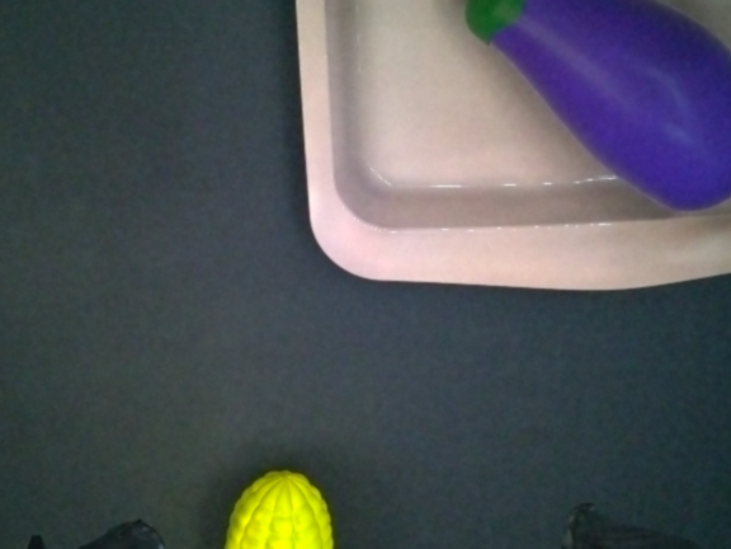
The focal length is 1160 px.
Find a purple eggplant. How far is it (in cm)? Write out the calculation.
Location: (689, 153)
Endpoints: (567, 130), (685, 12)
Span in the image = sqrt((685 - 567)^2 + (130 - 12)^2) = 167 px
Physical span ≈ 3.4 cm
Distance from the camera = focal length * physical span / span in the image = 1160 * 3.4 / 167 = 23.6 cm
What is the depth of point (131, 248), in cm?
28.0
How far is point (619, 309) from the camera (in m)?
0.30
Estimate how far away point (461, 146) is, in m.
0.27
